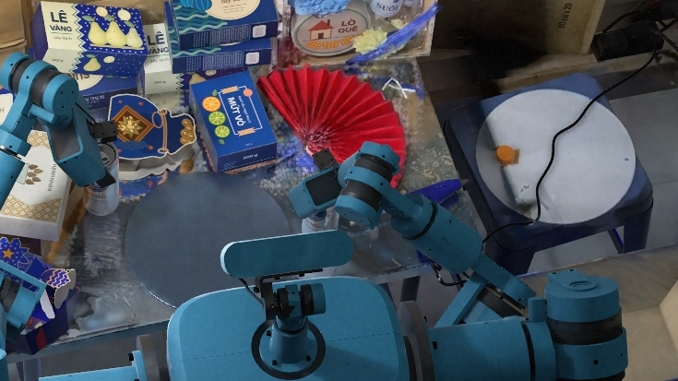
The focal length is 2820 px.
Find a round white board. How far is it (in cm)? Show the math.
Position in the image: (579, 160)
Edges: (554, 156), (630, 183)
Size in pixels = sqrt((630 - 554)^2 + (183 - 156)^2) = 81 px
Physical size: about 12.6 cm
Distance from the camera = focal length * physical size / size in pixels = 2820 * 12.6 / 81 = 438.7 cm
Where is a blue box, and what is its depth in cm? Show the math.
Position in the image: (237, 122)
Edges: (216, 78), (249, 165)
Size in pixels = sqrt((249 - 216)^2 + (165 - 78)^2) = 93 px
Physical size: about 14.8 cm
Distance from the camera = focal length * physical size / size in pixels = 2820 * 14.8 / 93 = 448.8 cm
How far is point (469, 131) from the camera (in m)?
4.48
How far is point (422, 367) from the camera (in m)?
3.48
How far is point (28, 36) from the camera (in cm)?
442.1
